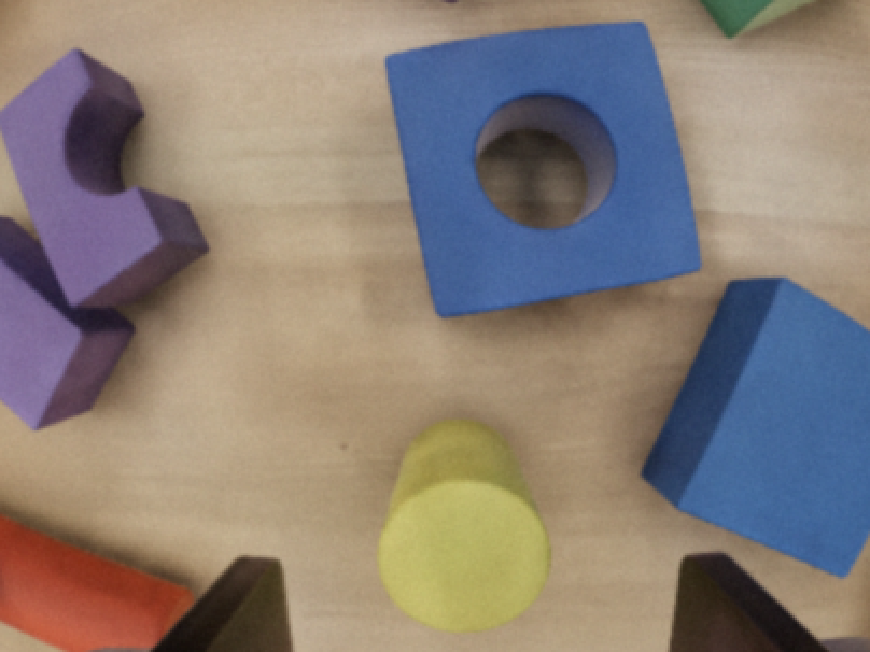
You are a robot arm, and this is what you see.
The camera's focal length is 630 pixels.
How far ahead, along the approach direction, is the blue block seen at (606, 91) from the gripper fingers (centimetres)? Tell me briefly.
Answer: About 7.3 cm.
Give me the side offset to the purple arch block seen at (76, 108), measured from the fingertips. In centimetres, please. Tell me briefly.
Answer: From here, 12.0 cm left.
Gripper fingertips — closer to the blue solid block seen at (774, 412) or the purple block seen at (46, 362)? Answer in a sentence.
Answer: It's the blue solid block.
Which ways, and how much each, should the gripper shift so its fingertips land on the small yellow cylinder seen at (459, 493) (centimetres)? Answer in a sentence.
Answer: Travel 0.3 cm left, 0.8 cm up and 3.6 cm forward.
